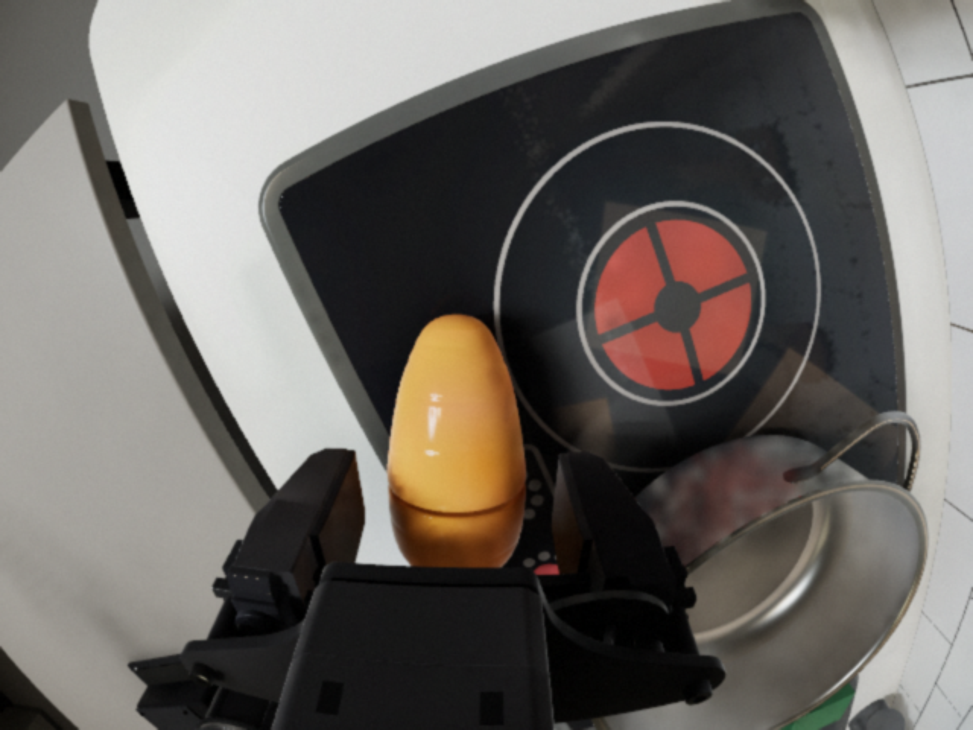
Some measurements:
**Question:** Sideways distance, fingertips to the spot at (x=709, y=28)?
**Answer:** Right 73 millimeters.

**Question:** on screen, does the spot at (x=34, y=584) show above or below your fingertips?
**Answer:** Below.

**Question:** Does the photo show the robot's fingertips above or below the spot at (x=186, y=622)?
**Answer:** Above.

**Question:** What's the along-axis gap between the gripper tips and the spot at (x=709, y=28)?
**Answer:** Approximately 39 millimeters.

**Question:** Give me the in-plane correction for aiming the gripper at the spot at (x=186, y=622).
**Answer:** Left 249 millimeters, down 254 millimeters.

